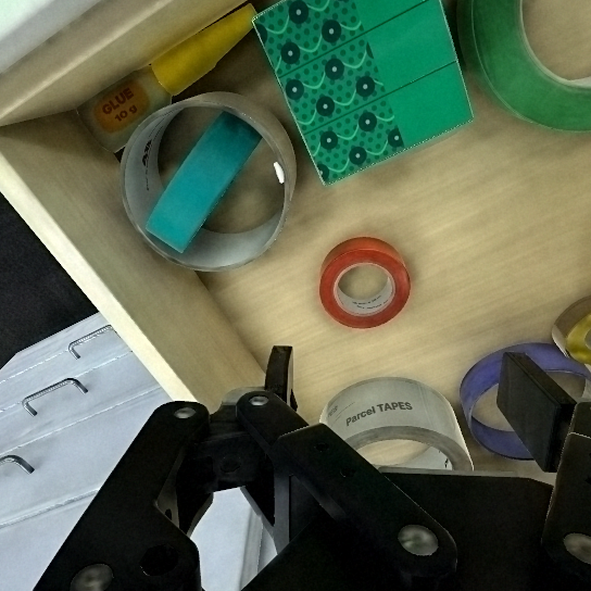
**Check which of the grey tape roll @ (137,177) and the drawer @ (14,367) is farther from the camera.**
The drawer.

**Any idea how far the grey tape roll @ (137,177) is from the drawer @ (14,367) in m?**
0.954 meters.

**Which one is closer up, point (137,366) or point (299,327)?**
Point (299,327).

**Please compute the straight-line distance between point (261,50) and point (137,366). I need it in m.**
0.524 meters.

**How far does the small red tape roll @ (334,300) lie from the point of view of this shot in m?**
0.272 meters.

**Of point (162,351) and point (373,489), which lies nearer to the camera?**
Point (373,489).

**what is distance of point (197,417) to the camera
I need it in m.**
0.111 meters.

